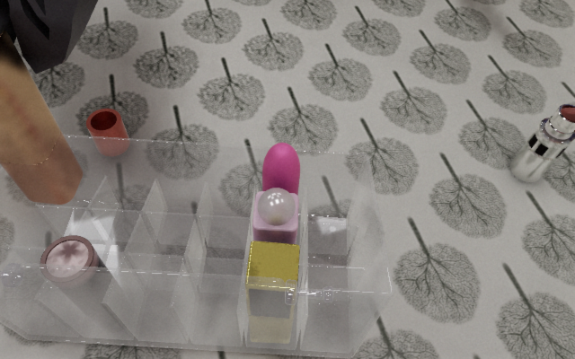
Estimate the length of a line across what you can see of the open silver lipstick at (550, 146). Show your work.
True size: about 2.2 cm
Edge pixels: (533, 131), (560, 155)
Apparent size = sqrt((560 - 533)^2 + (155 - 131)^2) = 36 px
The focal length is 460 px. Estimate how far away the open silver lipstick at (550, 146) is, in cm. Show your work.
Distance from the camera = focal length * true size / apparent size = 460 * 2.2 / 36 = 28.1 cm
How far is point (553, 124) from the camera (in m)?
0.28
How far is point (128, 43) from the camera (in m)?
0.38
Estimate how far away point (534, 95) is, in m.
0.36
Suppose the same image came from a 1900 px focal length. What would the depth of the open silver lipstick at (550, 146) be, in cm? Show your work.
Distance from the camera = focal length * true size / apparent size = 1900 * 2.2 / 36 = 116.1 cm
